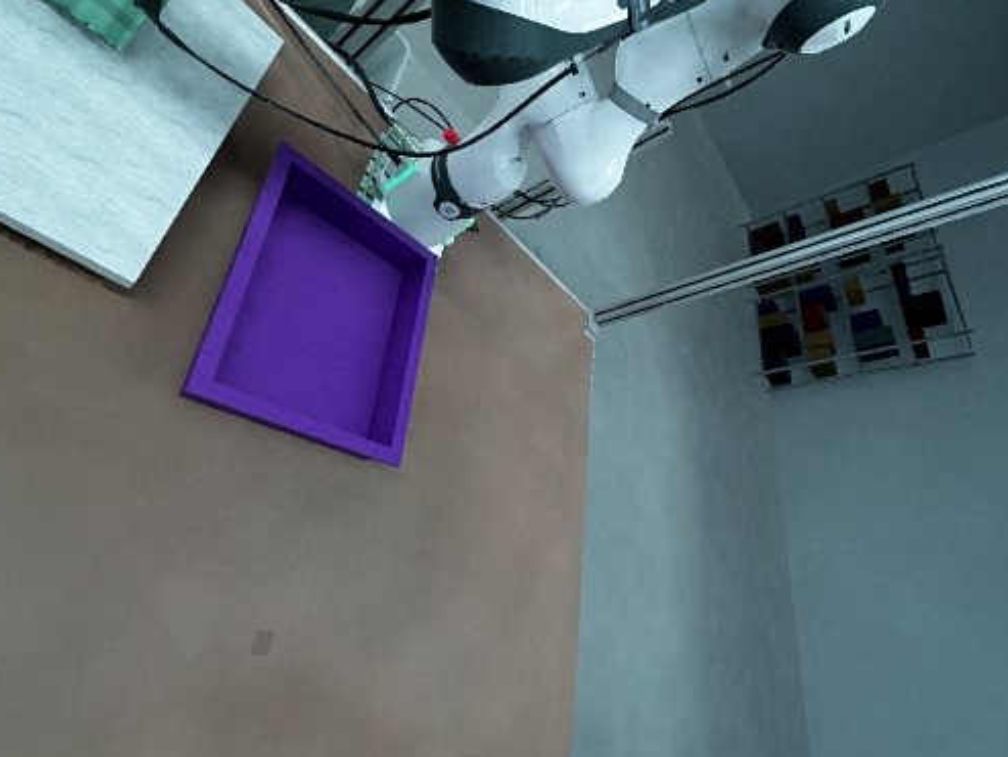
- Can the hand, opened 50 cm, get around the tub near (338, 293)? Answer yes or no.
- yes
